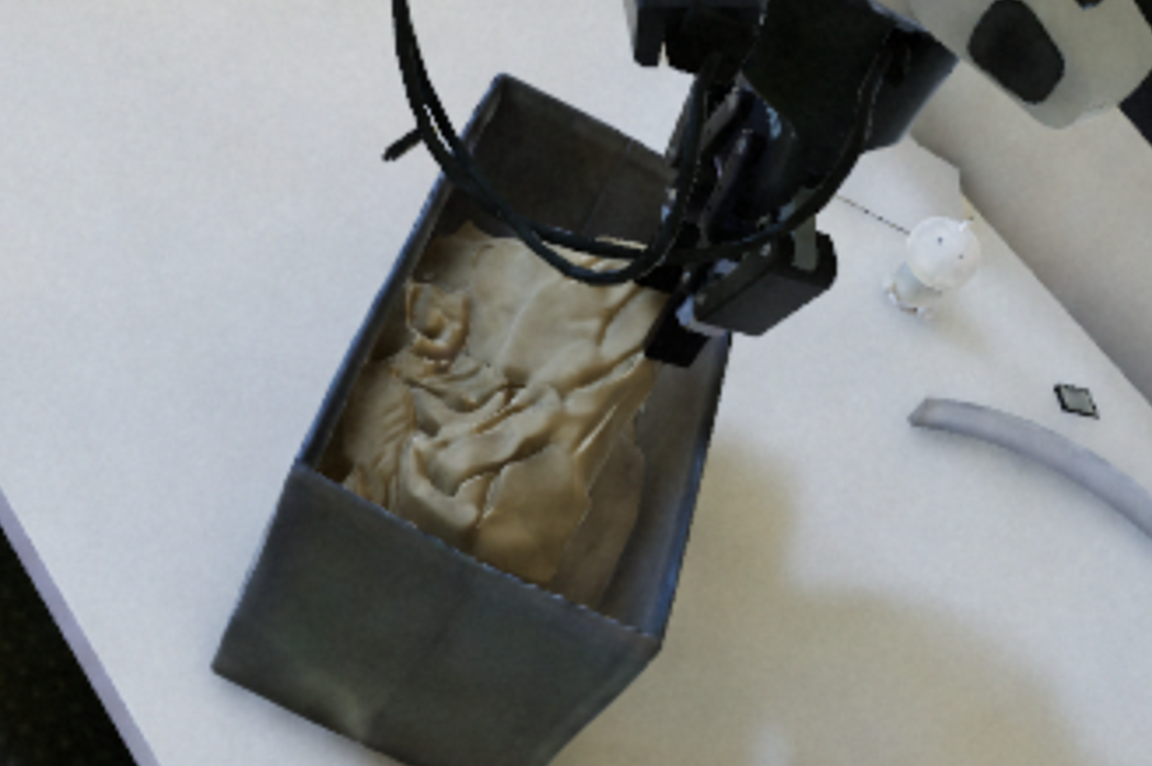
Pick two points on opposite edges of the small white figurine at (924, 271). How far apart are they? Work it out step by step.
Real size ≈ 6.8 cm
Endpoints: (893, 303), (969, 227)
Size in the image = √((969 - 893)² + (303 - 227)²) = 107 px
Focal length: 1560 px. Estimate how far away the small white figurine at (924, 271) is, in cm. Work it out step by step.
Depth = focal length × real size / size in the image = 1560 × 6.8 / 107 = 99.1 cm
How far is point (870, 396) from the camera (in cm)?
92.7
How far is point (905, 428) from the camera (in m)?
0.92
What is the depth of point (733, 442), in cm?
84.9
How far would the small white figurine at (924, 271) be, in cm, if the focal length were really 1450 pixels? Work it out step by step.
Depth = focal length × real size / size in the image = 1450 × 6.8 / 107 = 92.1 cm
